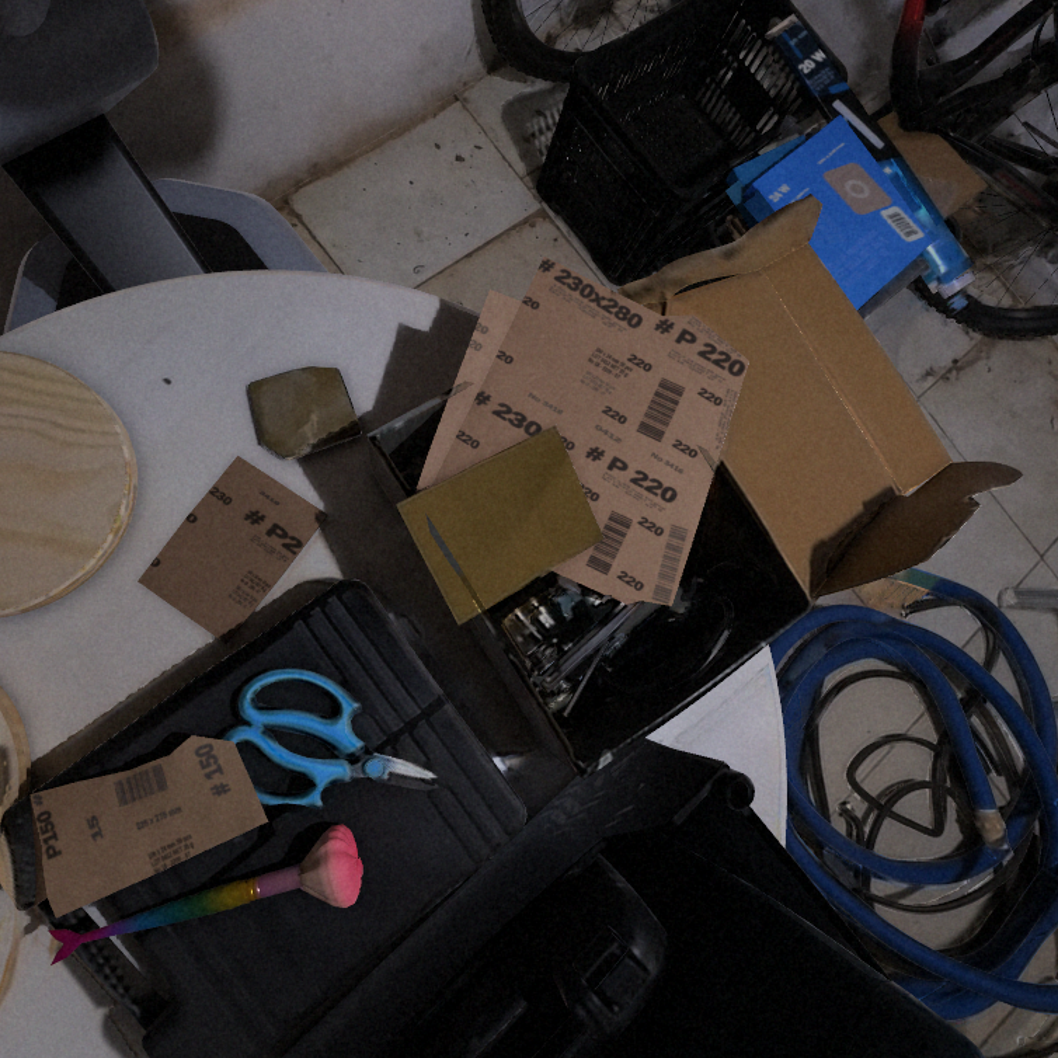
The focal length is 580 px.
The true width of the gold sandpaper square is 12.9 centimeters.
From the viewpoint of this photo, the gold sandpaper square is 41.8 centimeters away.
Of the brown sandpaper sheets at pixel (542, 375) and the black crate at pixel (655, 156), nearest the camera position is the brown sandpaper sheets.
